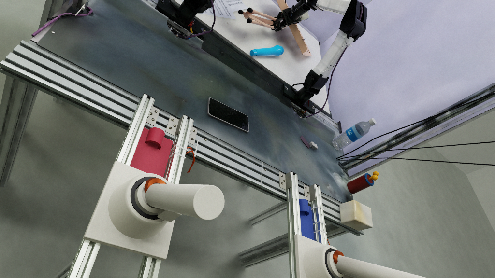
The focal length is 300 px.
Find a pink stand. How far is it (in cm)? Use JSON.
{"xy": [260, 20], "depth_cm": 133.6}
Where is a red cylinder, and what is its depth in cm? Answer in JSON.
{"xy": [366, 182], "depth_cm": 122.5}
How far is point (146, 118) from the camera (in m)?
0.758
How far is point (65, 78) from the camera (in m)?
0.714
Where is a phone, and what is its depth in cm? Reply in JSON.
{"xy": [217, 113], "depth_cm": 97.0}
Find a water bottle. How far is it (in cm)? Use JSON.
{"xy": [359, 128], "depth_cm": 129.9}
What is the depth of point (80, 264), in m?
0.516
